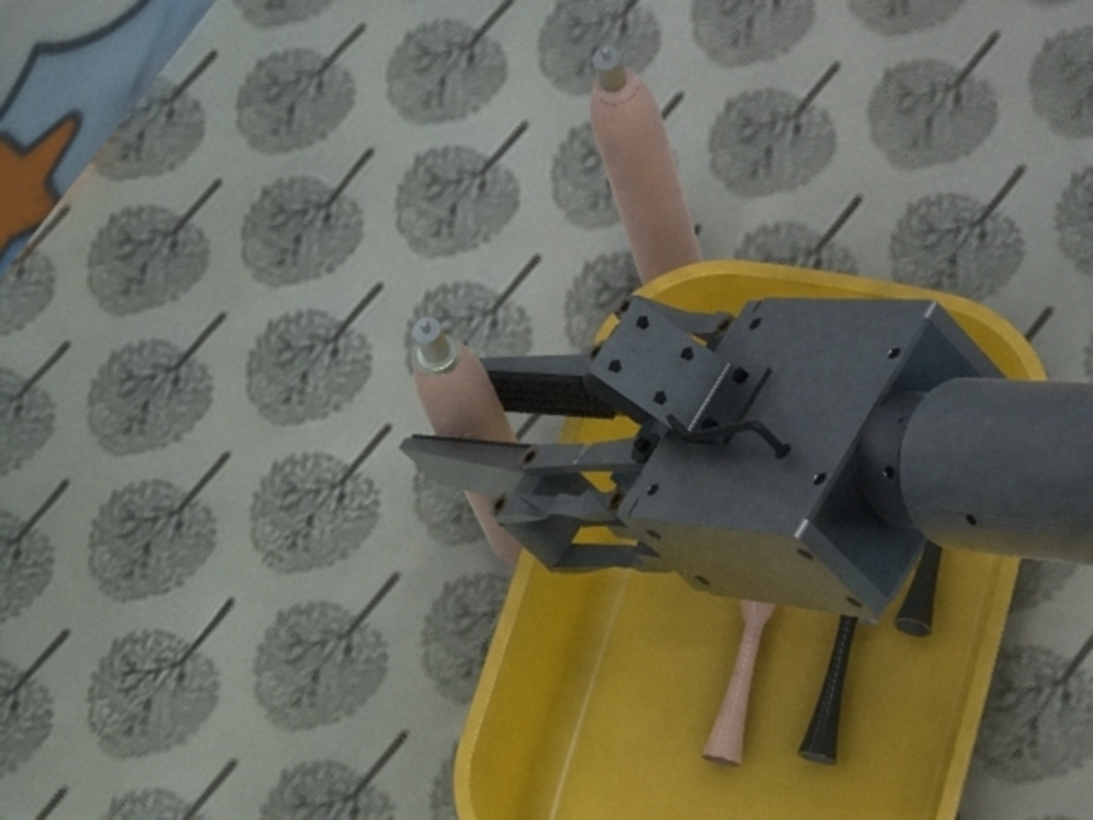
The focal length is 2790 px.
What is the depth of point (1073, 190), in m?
1.041
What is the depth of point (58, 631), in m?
1.037
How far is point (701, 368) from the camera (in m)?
0.812
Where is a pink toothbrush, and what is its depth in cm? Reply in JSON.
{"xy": [458, 386], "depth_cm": 90.3}
